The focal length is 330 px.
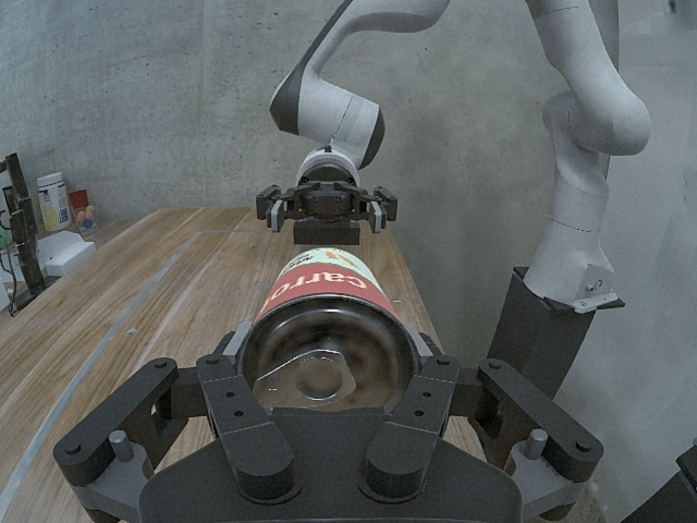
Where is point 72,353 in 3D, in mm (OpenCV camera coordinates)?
(-387, 129, 337)

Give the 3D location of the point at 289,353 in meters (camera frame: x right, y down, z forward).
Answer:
(-0.021, 0.032, 0.111)

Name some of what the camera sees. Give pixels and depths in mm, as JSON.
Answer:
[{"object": "white tub", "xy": [56, 192], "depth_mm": 844}]

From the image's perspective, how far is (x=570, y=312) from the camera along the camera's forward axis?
1.623 ft

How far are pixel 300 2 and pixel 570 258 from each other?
940mm

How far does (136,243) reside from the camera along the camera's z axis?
69.7 cm

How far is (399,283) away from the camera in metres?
0.57

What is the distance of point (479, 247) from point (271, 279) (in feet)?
2.58

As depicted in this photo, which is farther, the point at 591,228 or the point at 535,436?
the point at 591,228

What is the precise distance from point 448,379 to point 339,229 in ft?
1.17

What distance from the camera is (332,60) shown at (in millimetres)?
821

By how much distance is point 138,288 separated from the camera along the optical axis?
1.680 ft

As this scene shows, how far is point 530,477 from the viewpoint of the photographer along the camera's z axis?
0.198ft

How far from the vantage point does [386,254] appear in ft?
2.26

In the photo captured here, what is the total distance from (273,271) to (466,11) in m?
0.93

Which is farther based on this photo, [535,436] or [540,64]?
[540,64]

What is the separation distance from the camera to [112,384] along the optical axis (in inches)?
12.12

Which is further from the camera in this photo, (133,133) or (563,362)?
(133,133)
